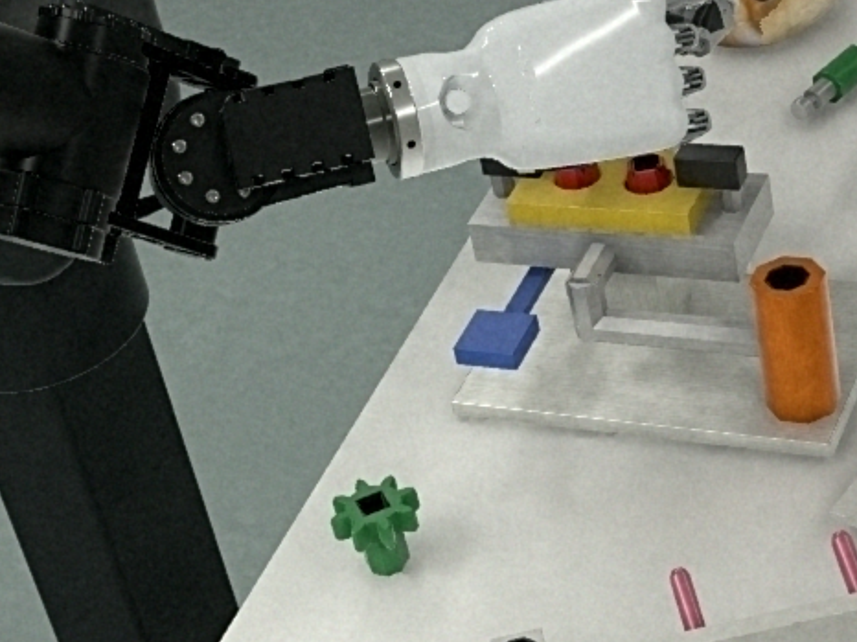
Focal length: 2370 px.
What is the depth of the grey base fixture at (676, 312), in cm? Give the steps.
Real span ≈ 15.8 cm
Opposite edges: (662, 439), (696, 143)
Apparent span = √((696 - 662)² + (439 - 143)²) = 298 px
Distance from the camera = focal length × real span / apparent span = 2370 × 15.8 / 298 = 125.7 cm
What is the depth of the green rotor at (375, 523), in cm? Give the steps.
Real span ≈ 4.4 cm
Opposite edges: (331, 520), (417, 527)
Apparent span = √((417 - 331)² + (527 - 520)²) = 86 px
Distance from the camera = focal length × real span / apparent span = 2370 × 4.4 / 86 = 121.3 cm
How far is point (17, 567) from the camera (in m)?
2.52
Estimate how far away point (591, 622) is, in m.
1.17
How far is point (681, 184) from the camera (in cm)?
126.2
